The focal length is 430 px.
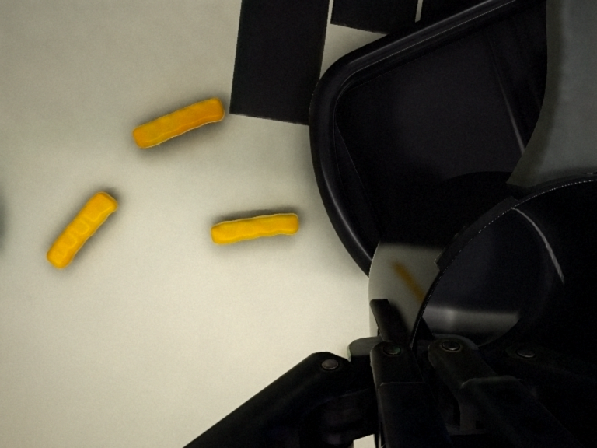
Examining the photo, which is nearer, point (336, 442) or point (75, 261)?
point (336, 442)

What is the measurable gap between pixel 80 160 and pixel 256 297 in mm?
134

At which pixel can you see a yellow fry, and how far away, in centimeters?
(82, 225), 25.2 centimeters

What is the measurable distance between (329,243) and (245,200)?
5.9 cm

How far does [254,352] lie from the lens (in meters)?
0.286

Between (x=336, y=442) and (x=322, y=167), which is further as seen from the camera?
(x=322, y=167)

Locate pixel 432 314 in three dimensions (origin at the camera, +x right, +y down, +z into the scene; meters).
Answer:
(0.068, 0.046, 0.219)

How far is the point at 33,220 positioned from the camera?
0.261 metres

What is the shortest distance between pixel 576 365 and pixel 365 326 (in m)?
0.182

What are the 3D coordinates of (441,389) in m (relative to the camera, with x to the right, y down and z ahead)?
(0.039, 0.046, 0.120)

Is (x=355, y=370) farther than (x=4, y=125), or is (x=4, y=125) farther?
(x=4, y=125)

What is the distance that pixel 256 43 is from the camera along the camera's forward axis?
0.820 ft

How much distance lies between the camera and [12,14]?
9.42 inches

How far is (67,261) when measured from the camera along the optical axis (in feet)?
0.842

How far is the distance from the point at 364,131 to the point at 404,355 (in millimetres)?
170

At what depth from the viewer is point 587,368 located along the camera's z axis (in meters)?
0.108

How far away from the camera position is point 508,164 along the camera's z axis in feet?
0.886

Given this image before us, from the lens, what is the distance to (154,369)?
28.4 centimetres
